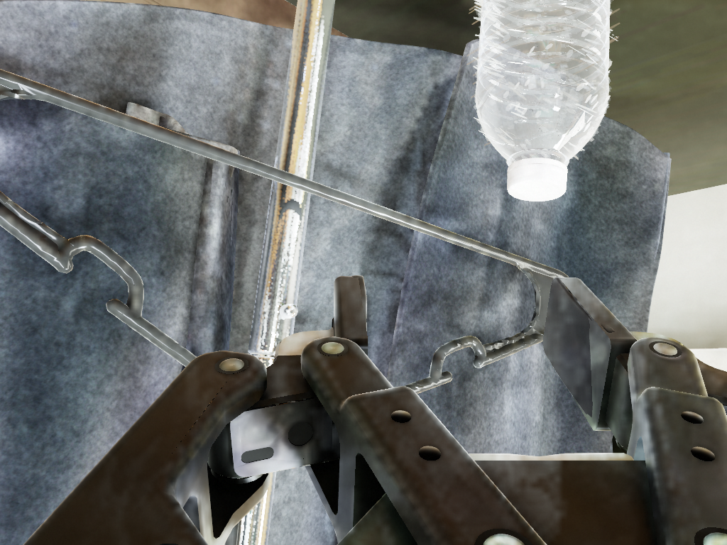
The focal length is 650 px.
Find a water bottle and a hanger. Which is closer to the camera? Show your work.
Water bottle: at (525, 91), depth: about 30.0 cm
Hanger: at (543, 284), depth: about 44.8 cm
Depths: 30.0 < 44.8
Answer: water bottle
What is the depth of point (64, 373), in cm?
31.7
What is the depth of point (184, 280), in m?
0.365
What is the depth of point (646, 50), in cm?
52.4
